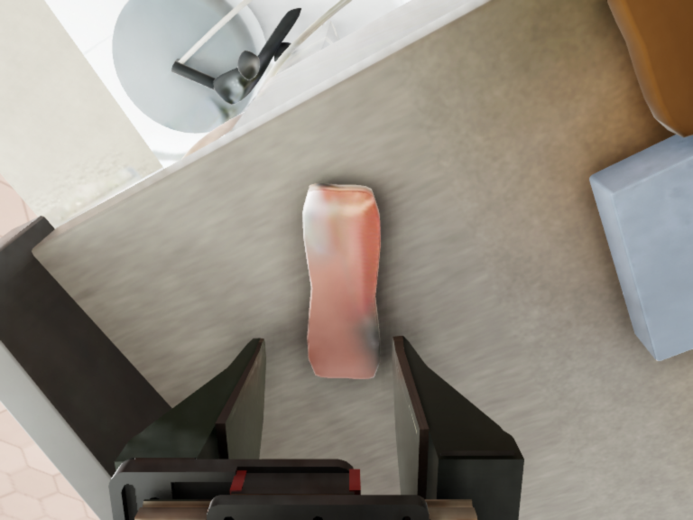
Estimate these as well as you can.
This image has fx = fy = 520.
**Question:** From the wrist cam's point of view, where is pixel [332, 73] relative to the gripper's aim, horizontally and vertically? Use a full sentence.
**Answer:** Getting the TCP in line with pixel [332, 73] takes 0 millimetres to the right and 116 millimetres up.

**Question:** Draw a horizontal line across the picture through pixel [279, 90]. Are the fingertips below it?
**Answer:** Yes.

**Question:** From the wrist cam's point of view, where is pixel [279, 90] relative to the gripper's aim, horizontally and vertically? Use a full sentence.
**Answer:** Getting the TCP in line with pixel [279, 90] takes 28 millimetres to the left and 111 millimetres up.

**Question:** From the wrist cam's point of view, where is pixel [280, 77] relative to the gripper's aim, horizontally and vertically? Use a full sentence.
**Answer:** Getting the TCP in line with pixel [280, 77] takes 34 millimetres to the left and 122 millimetres up.

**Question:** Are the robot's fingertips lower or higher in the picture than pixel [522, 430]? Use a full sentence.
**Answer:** In the picture, the robot's fingertips appear higher than pixel [522, 430].

